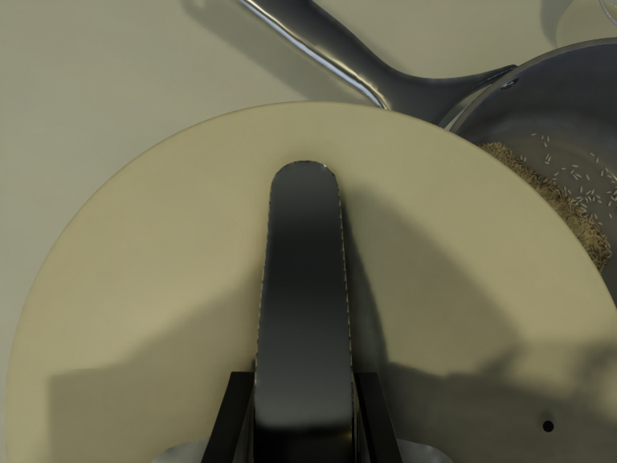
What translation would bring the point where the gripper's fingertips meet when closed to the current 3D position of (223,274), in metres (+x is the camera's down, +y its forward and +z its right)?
(-0.037, 0.009, -0.026)

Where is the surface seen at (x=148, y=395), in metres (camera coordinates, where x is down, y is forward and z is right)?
(0.052, 0.136, -0.051)

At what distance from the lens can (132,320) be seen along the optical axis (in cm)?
13.8

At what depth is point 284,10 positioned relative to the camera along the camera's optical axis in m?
0.213

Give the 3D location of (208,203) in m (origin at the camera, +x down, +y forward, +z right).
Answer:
(-0.009, 0.139, -0.032)

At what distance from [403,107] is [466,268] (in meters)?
0.115

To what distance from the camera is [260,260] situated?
13.6 cm

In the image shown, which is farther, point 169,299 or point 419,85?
point 419,85

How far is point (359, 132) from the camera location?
5.42 inches

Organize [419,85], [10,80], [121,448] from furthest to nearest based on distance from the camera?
[10,80] → [419,85] → [121,448]

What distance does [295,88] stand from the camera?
33.9 cm

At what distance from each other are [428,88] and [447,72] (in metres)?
0.131

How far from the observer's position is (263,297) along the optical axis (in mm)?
119

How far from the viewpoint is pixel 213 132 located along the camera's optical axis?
0.462 ft

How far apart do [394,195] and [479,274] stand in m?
0.036

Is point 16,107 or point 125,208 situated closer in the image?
point 125,208

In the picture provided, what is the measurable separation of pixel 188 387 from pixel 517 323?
0.341 feet

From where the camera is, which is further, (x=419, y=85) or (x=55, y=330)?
(x=419, y=85)

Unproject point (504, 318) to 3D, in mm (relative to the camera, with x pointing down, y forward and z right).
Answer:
(27, 131, 60)

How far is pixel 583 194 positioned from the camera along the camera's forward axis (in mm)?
307

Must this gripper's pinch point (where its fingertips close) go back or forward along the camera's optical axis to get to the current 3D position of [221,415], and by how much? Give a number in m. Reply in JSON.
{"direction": "back", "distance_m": 0.023}

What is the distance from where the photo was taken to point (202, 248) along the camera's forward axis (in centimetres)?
13.7

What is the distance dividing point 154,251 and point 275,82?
0.784ft

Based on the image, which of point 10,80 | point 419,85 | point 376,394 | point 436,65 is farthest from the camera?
point 10,80

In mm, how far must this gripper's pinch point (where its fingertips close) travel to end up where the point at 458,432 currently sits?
47

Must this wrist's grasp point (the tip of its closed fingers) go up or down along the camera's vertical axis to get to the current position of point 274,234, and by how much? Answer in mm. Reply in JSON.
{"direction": "up", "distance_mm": 50}

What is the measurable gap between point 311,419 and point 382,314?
4.1cm
